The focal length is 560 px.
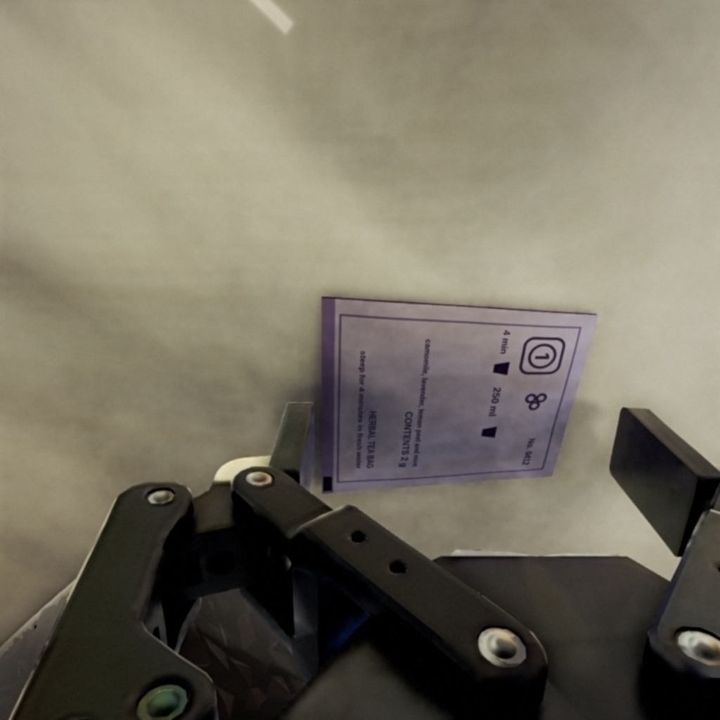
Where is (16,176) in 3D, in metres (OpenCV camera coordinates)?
(-0.084, -0.045, 0.137)

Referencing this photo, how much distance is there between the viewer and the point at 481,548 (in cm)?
20.6

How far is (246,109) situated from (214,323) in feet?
0.188

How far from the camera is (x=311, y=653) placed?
9.7cm

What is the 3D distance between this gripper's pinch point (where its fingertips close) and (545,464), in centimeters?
3.7

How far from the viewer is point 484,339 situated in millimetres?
157

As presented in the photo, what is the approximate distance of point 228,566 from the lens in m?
0.110

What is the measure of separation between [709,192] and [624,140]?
0.027 metres

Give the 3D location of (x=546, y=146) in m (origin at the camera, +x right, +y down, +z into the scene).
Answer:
(0.045, -0.051, 0.134)

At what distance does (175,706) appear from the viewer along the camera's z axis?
0.066 m

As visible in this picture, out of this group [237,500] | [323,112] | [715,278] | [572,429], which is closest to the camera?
[237,500]

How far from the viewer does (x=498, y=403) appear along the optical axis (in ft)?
0.548

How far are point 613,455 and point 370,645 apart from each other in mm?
109

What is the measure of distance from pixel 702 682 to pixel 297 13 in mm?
136

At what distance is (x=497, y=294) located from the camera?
154 millimetres

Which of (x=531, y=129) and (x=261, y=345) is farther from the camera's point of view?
(x=261, y=345)

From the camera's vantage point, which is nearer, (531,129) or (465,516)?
(531,129)

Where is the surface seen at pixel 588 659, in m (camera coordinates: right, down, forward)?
(0.031, 0.041, 0.076)

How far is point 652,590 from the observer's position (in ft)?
0.291

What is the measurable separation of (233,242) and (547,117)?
0.082 metres

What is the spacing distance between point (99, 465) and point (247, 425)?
0.053 meters

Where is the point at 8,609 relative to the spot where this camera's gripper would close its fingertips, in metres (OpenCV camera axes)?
(-0.169, 0.081, 0.051)

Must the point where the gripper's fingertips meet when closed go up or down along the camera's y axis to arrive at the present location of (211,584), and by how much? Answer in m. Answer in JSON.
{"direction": "down", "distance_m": 0.026}

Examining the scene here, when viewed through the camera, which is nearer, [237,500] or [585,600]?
[585,600]

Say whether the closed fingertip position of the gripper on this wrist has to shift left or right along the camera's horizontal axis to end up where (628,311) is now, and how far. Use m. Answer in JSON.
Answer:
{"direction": "right", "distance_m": 0.046}

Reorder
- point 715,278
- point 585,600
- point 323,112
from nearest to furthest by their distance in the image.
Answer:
1. point 585,600
2. point 323,112
3. point 715,278

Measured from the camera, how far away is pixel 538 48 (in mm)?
123
